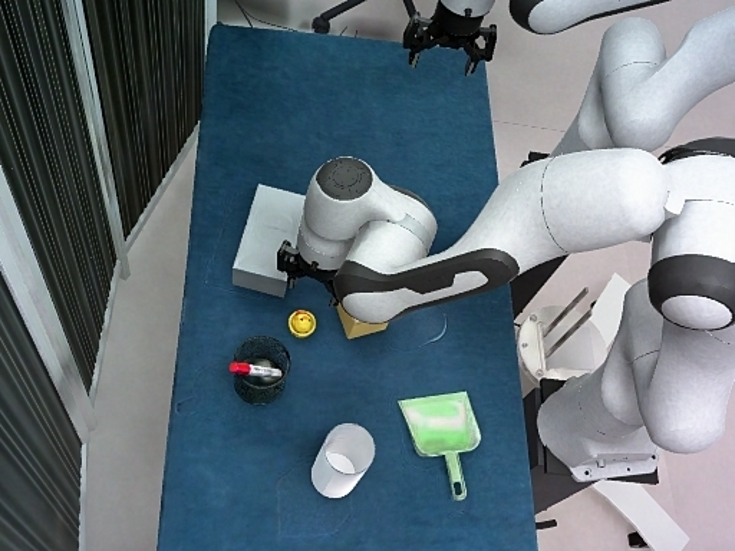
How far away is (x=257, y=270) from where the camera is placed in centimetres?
139.4

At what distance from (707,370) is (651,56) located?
578 millimetres

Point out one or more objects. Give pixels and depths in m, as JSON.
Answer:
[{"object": "black pen cup", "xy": [261, 393], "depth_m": 1.361}, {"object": "light green dustpan", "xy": [451, 431], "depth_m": 1.392}, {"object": "tall cylinder", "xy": [342, 468], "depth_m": 1.328}]

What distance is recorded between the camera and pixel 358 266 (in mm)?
1008

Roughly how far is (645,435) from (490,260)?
2.043 feet

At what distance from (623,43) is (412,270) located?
2.170ft

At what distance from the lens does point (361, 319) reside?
1038mm

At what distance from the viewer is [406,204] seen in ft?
3.445

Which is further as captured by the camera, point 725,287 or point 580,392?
point 580,392

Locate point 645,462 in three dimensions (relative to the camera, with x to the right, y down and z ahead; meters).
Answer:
(0.484, 0.327, 1.416)

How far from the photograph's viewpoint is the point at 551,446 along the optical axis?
1392mm

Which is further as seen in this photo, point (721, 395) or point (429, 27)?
point (429, 27)

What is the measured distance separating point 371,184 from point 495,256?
0.674ft

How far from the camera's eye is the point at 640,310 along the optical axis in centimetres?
113.6

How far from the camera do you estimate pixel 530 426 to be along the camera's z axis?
1.458 m

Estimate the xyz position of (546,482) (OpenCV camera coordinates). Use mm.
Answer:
(331, 384, 1504)

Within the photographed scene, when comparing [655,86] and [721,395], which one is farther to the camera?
[655,86]

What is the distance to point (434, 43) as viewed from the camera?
129.0cm
